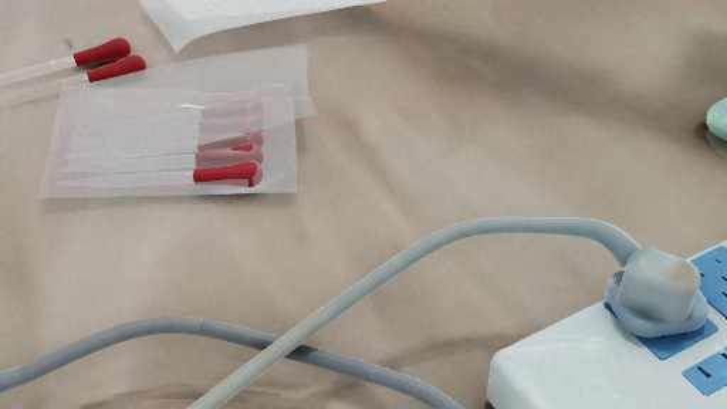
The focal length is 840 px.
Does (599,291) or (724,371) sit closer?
(724,371)

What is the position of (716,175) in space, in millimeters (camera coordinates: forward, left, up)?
(488, -204, 17)

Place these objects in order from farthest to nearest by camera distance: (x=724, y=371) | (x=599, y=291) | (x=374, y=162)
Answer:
1. (x=374, y=162)
2. (x=599, y=291)
3. (x=724, y=371)

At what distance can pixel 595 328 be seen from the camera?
0.360 m

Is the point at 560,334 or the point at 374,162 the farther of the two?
the point at 374,162

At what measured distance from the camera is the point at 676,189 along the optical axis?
47.8 cm

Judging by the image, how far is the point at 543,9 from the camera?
0.644 metres

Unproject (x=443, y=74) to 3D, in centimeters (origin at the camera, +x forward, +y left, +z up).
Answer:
(57.3, -5.5, 8.8)

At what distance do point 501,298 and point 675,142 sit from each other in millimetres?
177

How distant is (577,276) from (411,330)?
0.304ft

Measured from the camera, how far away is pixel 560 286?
421 mm

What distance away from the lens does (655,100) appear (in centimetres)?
54.8

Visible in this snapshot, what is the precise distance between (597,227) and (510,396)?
0.270 ft

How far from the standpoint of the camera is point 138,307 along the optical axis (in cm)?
41.1

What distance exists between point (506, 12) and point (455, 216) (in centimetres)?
24.3

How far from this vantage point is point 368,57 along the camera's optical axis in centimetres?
59.1

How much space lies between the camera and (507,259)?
43.6 centimetres
